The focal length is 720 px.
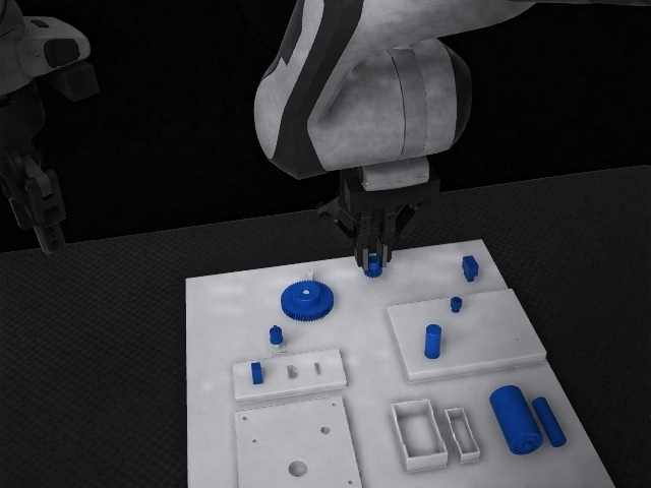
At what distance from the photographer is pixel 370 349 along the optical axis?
793 mm

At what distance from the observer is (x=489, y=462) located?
0.675 meters

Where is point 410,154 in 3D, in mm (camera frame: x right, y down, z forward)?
(72, -76, 606)

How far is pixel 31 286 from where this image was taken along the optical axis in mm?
909

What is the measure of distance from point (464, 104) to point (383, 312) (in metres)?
0.320

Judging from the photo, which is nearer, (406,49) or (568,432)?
(406,49)

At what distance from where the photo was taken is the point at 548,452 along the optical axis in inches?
26.79

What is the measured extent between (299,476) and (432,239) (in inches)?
15.55

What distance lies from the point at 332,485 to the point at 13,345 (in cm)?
41.9

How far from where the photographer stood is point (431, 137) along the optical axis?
0.590 m

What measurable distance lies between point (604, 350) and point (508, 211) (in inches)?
10.39

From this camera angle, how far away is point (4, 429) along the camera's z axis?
29.00 inches

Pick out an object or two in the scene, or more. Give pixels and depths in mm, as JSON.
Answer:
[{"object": "thin blue cylinder", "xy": [552, 436], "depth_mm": 680}, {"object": "thick blue cylinder", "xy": [512, 399], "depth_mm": 691}, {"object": "larger blue gear", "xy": [297, 300], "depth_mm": 834}]

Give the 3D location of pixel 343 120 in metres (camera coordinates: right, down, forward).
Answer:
(0.014, -0.097, 0.563)

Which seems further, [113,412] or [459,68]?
[113,412]

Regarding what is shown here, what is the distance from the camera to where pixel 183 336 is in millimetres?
831

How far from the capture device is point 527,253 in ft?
3.015

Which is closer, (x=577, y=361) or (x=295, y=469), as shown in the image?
(x=295, y=469)
